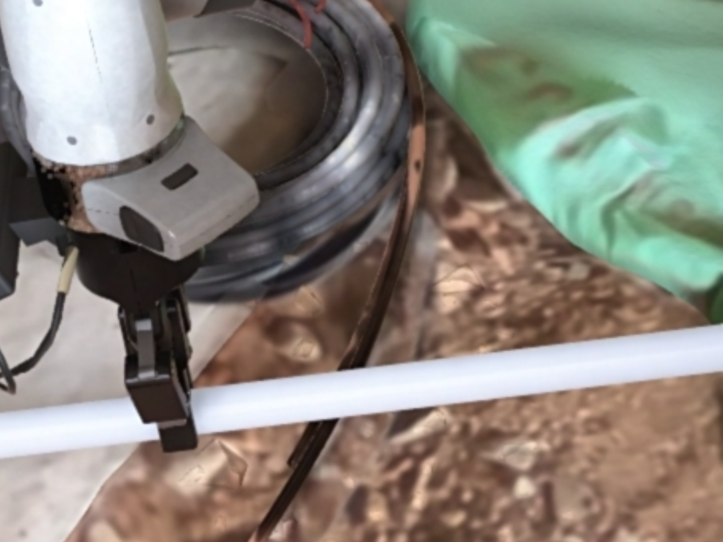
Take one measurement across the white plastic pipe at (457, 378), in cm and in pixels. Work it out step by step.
Real size ≈ 2.7 cm
Opposite edges: (455, 357), (461, 403)
Size in pixels = √((461 - 455)² + (403 - 357)²) = 46 px
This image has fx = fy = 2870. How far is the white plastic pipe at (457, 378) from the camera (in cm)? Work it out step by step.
Distance = focal length · real size / size in pixels = 2870 · 2.7 / 46 = 168.5 cm
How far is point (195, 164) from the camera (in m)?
1.561
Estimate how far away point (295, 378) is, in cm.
169.7
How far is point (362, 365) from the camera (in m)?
1.826
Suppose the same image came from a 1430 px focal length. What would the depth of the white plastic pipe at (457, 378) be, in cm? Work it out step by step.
Distance = focal length · real size / size in pixels = 1430 · 2.7 / 46 = 83.9 cm
